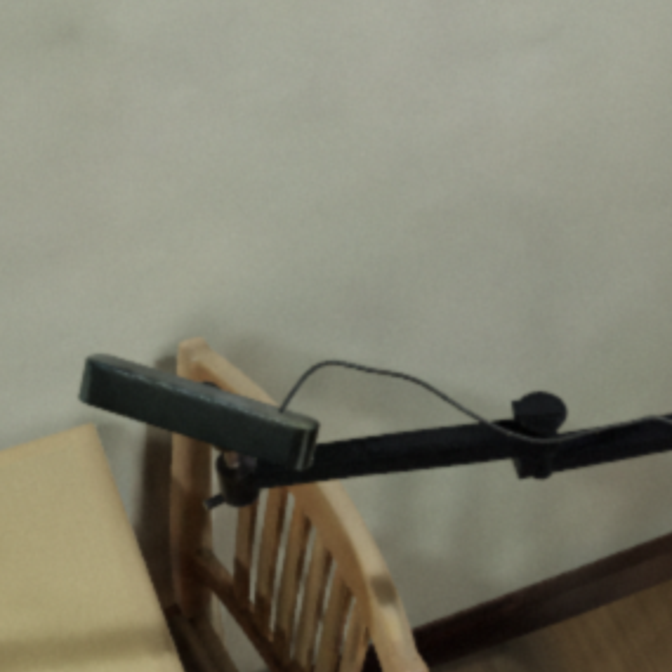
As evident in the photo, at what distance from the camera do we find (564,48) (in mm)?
1784

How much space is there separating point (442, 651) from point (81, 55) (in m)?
1.262

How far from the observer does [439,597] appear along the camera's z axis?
245.3cm

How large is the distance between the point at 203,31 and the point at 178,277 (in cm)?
30.7

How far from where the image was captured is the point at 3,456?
1.841 meters

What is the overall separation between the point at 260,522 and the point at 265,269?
0.439m

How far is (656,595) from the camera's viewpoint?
2.585 metres

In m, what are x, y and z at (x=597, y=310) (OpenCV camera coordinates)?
(0.323, -0.032, 2.121)

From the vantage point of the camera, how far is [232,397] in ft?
3.862

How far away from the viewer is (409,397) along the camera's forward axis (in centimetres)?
209.7

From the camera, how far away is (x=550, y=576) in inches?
99.67

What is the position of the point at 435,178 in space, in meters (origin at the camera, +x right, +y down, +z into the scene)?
(0.106, -0.169, 1.845)

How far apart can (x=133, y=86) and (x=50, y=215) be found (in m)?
0.162

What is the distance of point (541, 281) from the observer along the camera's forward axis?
203.9 cm

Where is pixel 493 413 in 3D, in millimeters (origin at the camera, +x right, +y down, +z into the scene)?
(201, 99, 2190)

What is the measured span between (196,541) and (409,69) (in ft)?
2.056

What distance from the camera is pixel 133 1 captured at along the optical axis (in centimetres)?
153.7

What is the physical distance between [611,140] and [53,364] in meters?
0.660
